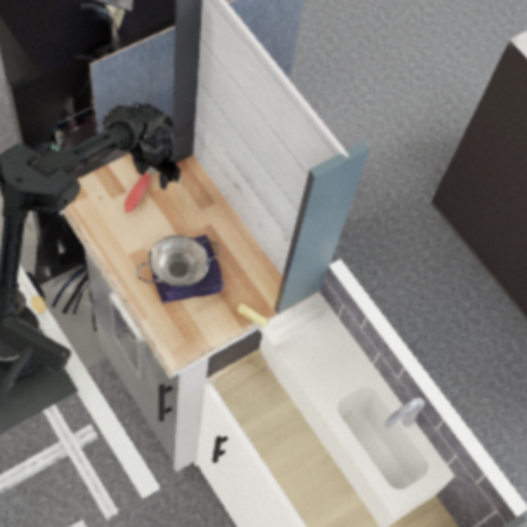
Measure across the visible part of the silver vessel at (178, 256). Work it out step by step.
True size ≈ 8.3 cm
Edge pixels: (178, 236), (178, 285)
Size in the image = 285 − 236 = 49 px
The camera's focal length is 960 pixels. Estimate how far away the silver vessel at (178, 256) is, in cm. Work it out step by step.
Distance from the camera = focal length × true size / size in the image = 960 × 8.3 / 49 = 162.6 cm
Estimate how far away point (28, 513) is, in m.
2.02
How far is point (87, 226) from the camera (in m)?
1.63
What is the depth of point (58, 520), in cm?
201.9
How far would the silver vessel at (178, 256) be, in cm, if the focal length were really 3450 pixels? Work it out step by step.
Distance from the camera = focal length × true size / size in the image = 3450 × 8.3 / 49 = 584.4 cm
